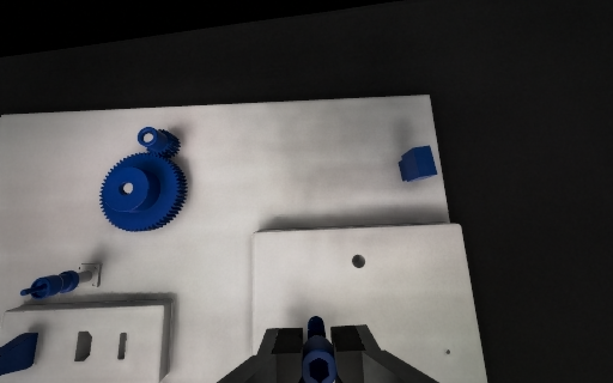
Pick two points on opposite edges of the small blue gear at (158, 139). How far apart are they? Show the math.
Real size ≈ 1.8 cm
Edges: (155, 153), (161, 130)
Apparent size = √((161 - 155)² + (153 - 130)²) = 24 px
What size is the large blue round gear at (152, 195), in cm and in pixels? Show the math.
Real size ≈ 6.4 cm
Edges: (103, 179), (182, 206)
Apparent size = √((182 - 103)² + (206 - 179)²) = 83 px
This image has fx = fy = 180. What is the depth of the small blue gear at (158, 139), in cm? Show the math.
Depth = focal length · real size / apparent size = 180 · 1.8 / 24 = 13.5 cm
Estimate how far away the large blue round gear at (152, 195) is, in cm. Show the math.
Depth = focal length · real size / apparent size = 180 · 6.4 / 83 = 13.9 cm
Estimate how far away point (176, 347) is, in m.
0.132
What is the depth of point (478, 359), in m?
0.116
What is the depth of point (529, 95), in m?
0.166
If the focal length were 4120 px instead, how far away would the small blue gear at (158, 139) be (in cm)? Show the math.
Depth = focal length · real size / apparent size = 4120 · 1.8 / 24 = 309.0 cm
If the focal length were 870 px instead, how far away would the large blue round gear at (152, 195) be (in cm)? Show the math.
Depth = focal length · real size / apparent size = 870 · 6.4 / 83 = 67.1 cm
